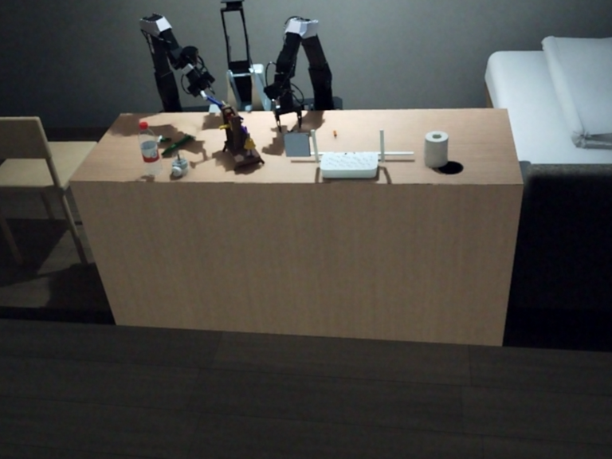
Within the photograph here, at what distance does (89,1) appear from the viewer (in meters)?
3.867

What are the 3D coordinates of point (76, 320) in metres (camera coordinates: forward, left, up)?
(2.952, 1.020, -0.406)

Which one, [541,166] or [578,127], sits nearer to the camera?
[541,166]

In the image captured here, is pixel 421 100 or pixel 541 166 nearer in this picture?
pixel 541 166

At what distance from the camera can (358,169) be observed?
232.0 cm

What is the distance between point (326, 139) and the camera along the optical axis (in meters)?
2.591

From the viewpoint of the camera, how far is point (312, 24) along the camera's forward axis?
99.80 inches

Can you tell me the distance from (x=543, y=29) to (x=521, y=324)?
68.86 inches

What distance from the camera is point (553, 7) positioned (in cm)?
355.8

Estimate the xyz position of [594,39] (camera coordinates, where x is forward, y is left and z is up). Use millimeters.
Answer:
(3497, -1460, 965)

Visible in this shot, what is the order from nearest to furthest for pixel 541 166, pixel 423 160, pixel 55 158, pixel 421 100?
pixel 541 166, pixel 423 160, pixel 55 158, pixel 421 100

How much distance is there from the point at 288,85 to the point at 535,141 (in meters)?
1.097

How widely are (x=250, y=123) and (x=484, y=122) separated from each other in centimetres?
91.5

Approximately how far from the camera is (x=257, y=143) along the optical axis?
261.0 centimetres

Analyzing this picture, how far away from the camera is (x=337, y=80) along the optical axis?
12.977 ft

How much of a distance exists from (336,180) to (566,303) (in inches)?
37.71

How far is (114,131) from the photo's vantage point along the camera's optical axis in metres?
2.788
